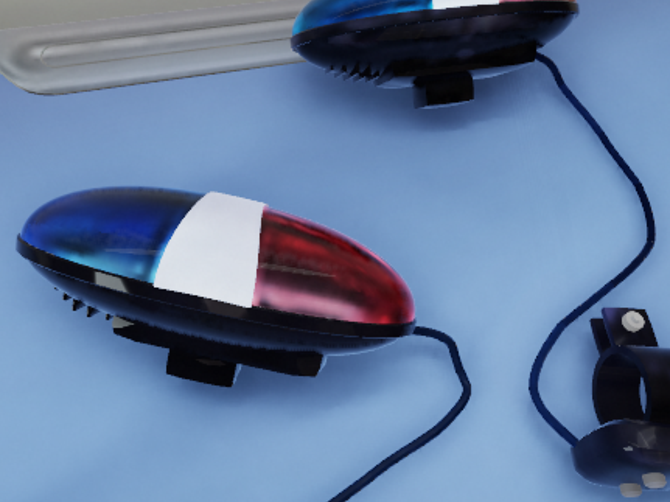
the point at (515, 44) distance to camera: 21.1 cm
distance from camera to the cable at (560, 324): 19.5 cm
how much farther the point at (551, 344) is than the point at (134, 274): 5.4 cm
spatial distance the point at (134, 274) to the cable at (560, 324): 13.7 cm
